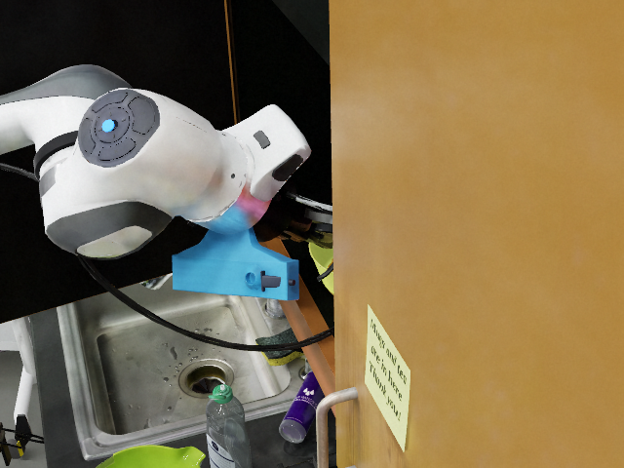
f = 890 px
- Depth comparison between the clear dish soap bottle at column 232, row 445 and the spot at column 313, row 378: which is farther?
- I think the spot at column 313, row 378.
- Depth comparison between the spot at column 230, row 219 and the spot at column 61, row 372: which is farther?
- I think the spot at column 61, row 372.
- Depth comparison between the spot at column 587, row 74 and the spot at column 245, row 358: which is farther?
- I think the spot at column 245, row 358.
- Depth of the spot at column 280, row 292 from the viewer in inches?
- Approximately 31.4 inches.
